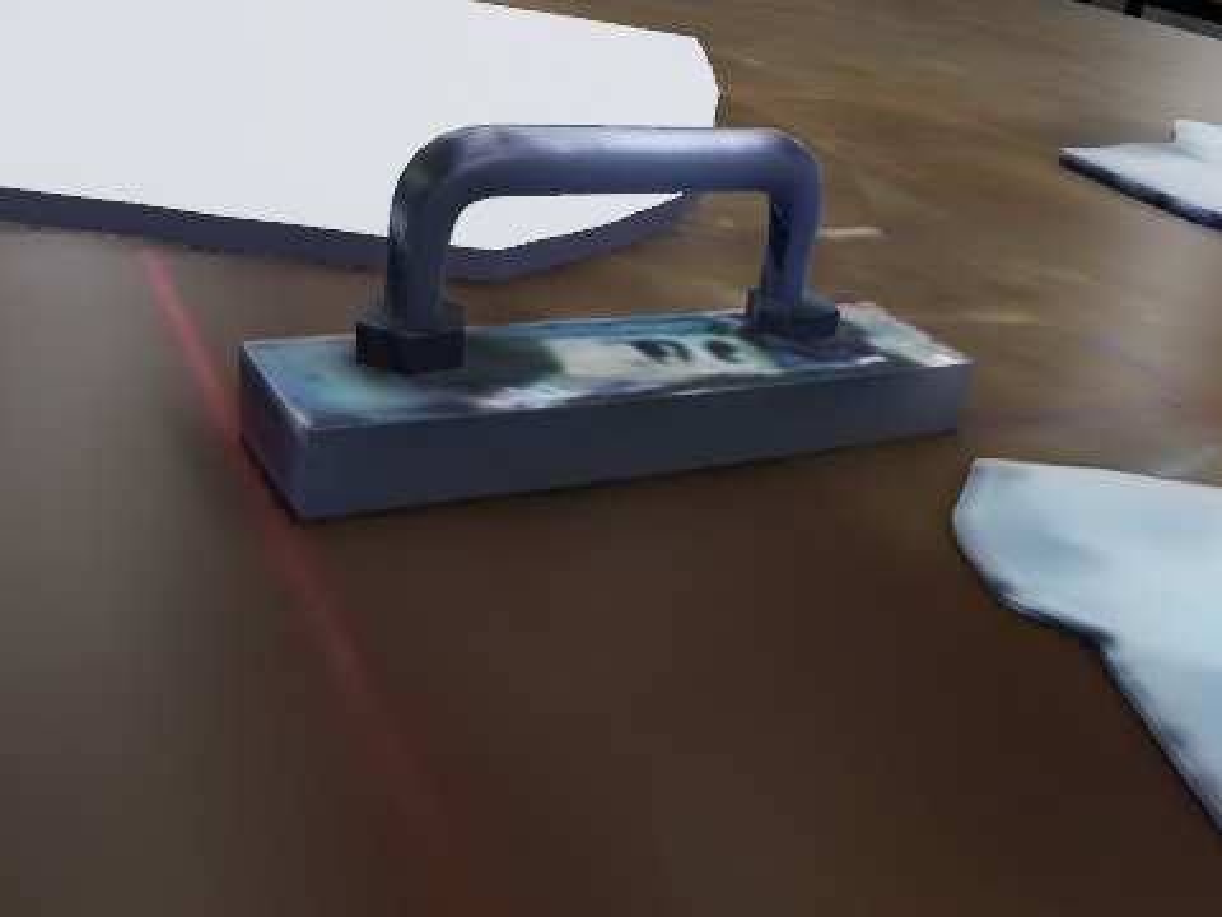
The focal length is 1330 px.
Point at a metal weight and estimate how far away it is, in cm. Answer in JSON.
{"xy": [319, 436], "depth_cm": 27.5}
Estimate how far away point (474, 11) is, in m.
0.884
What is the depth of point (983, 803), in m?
0.235
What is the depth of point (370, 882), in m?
0.195
